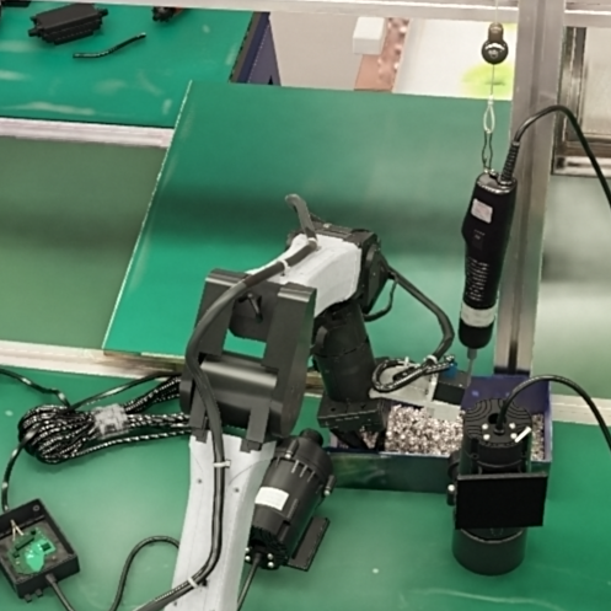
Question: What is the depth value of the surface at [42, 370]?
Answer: Approx. 1.81 m

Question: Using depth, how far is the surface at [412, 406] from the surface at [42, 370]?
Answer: Approx. 0.43 m

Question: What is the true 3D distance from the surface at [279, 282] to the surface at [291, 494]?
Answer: Approx. 0.31 m

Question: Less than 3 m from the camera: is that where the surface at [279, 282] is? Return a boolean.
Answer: True

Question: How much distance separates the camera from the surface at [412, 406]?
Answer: Approx. 1.73 m

